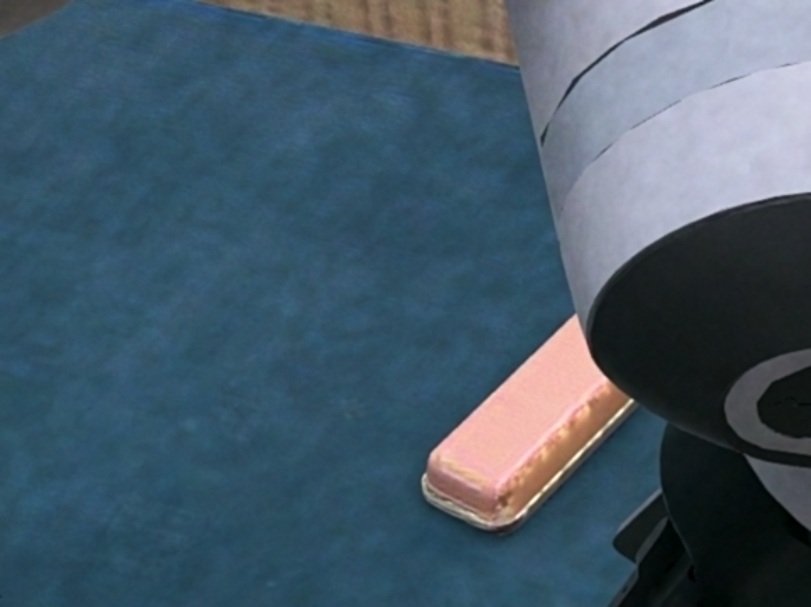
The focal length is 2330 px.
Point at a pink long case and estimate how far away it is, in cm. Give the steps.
Pixel: (499, 437)
Edges: (494, 392), (565, 466)
Size in the image = √((565 - 494)² + (466 - 392)²) = 103 px
True size ≈ 4.7 cm
Distance from the camera = focal length · true size / size in the image = 2330 · 4.7 / 103 = 106.3 cm
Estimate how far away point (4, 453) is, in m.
1.081
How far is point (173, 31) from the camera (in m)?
1.297
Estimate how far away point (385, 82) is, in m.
1.255
